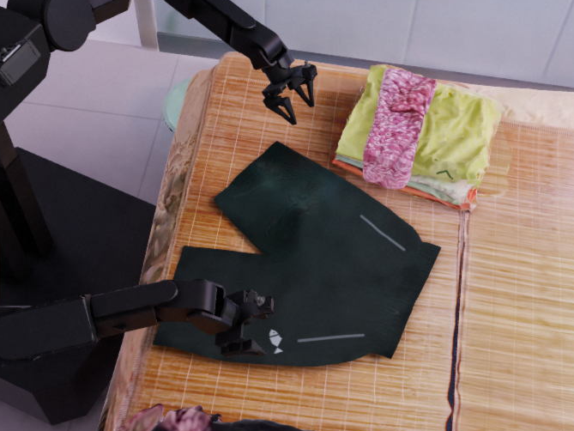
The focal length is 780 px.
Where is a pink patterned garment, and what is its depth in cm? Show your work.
Pixel: (393, 123)
Edge pixels: (379, 185), (412, 73)
Apparent size = √((412 − 379)² + (185 − 73)²) = 117 px
Real size ≈ 29.7 cm
Distance = focal length × real size / apparent size = 780 × 29.7 / 117 = 198.0 cm
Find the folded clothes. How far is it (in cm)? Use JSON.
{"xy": [449, 195], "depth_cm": 188.8}
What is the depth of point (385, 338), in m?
1.703
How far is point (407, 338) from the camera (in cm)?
172.6
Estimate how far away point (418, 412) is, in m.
1.636
